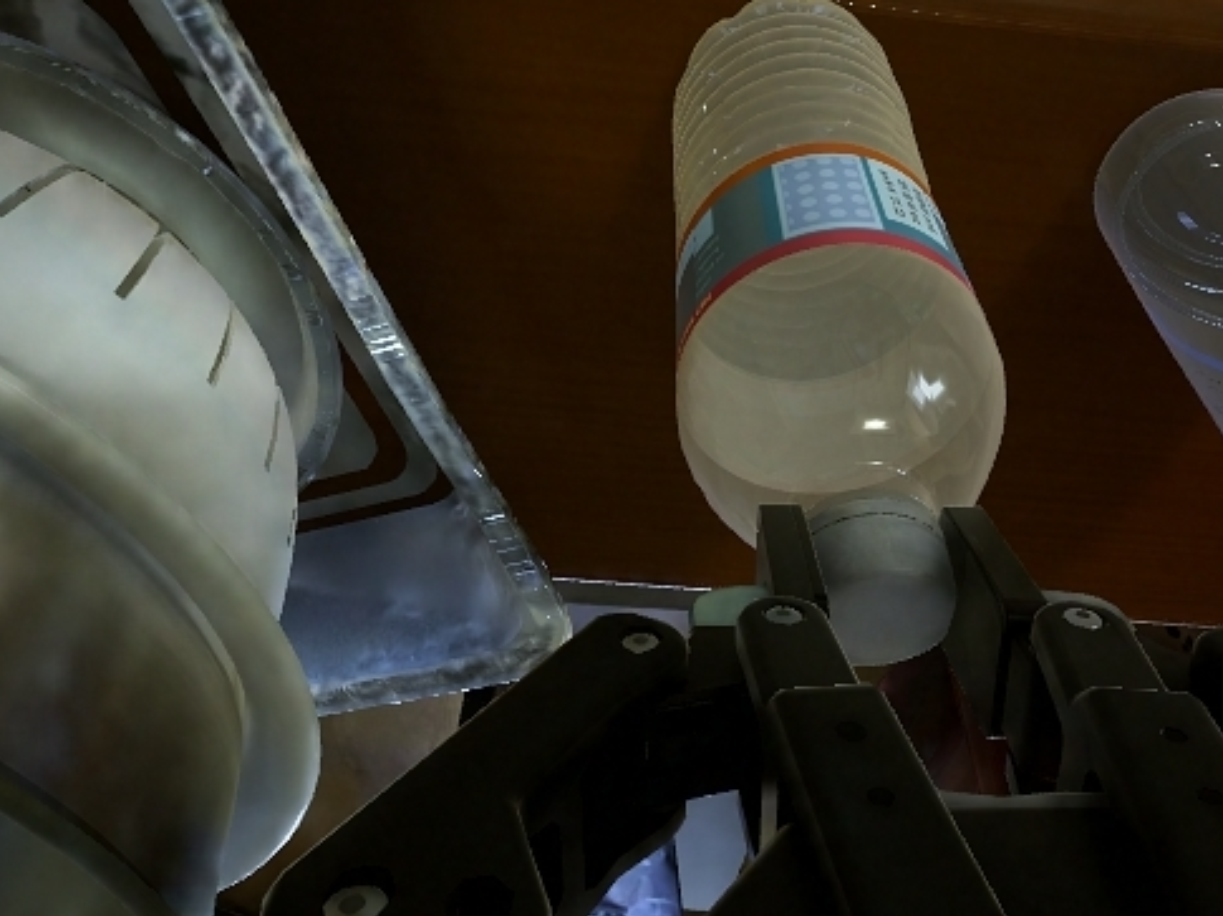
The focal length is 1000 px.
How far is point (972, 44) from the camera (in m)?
0.294
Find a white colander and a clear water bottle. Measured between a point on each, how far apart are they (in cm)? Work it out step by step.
White colander: pixel (117, 402), depth ~ 22.1 cm
Clear water bottle: pixel (848, 266), depth ~ 17.5 cm
Offset across the image ~ 15.6 cm
Depth offset = 22.1 - 17.5 = 4.6 cm
Straight-line distance = sqrt(offset across the image**2 + depth offset**2) = sqrt(15.6**2 + 4.6**2) = 16.3 cm
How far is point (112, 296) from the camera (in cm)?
23.6
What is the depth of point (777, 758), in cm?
9.9
